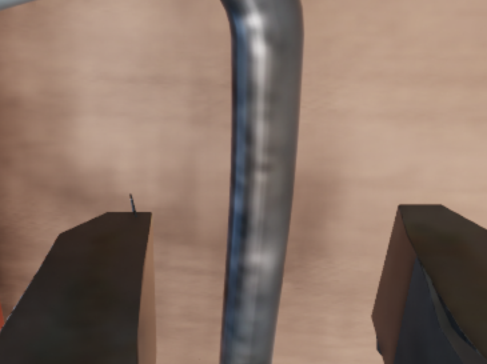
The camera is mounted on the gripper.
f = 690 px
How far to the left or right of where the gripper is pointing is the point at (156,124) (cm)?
1.9cm left
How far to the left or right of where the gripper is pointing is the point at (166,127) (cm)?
1.7cm left
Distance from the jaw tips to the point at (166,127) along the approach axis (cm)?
around 3.5cm
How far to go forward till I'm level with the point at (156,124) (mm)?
around 35mm
